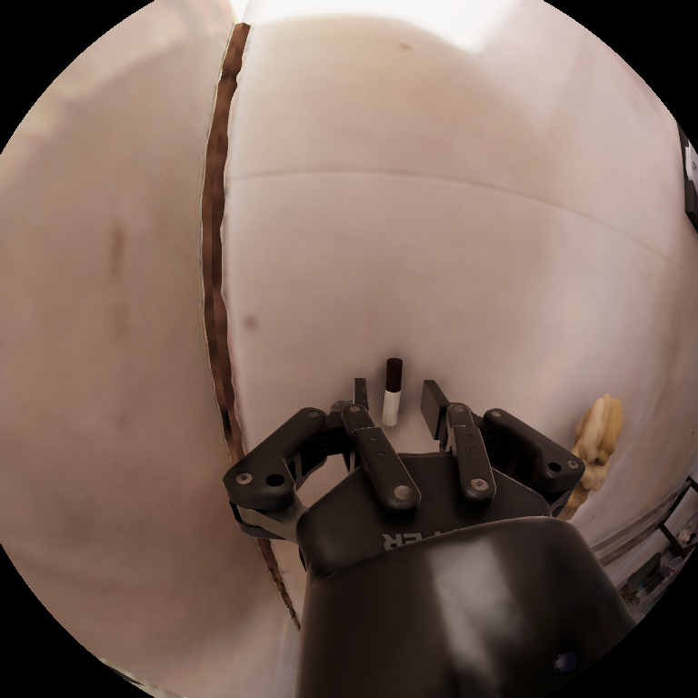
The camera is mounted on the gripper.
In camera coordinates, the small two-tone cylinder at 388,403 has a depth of 170 mm.
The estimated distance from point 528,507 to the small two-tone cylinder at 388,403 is 112 mm.
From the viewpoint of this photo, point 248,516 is 75 mm away.
